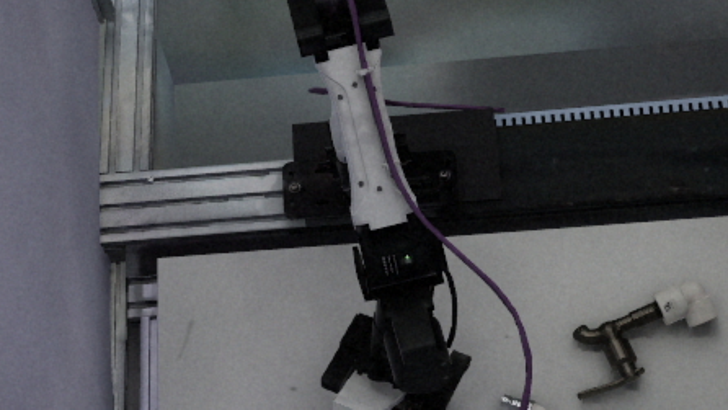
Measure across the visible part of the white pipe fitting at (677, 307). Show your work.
Physical size ~ 5.2 cm
Edge pixels: (662, 314), (707, 295)
Apparent size = sqrt((707 - 662)**2 + (314 - 295)**2) = 49 px
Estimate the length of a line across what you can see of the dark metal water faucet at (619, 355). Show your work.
Physical size ~ 7.1 cm
Edge pixels: (608, 321), (629, 383)
Apparent size = sqrt((629 - 608)**2 + (383 - 321)**2) = 65 px
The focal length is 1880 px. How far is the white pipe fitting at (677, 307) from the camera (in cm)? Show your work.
Depth = focal length * physical size / apparent size = 1880 * 5.2 / 49 = 199.5 cm
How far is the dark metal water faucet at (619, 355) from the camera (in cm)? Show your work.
Depth = focal length * physical size / apparent size = 1880 * 7.1 / 65 = 205.4 cm
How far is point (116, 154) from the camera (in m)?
2.221
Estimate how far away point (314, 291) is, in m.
2.100
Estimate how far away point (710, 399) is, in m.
1.985
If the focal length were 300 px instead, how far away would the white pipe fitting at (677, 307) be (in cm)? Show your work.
Depth = focal length * physical size / apparent size = 300 * 5.2 / 49 = 31.8 cm
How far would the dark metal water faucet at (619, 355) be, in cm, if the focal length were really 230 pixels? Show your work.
Depth = focal length * physical size / apparent size = 230 * 7.1 / 65 = 25.1 cm
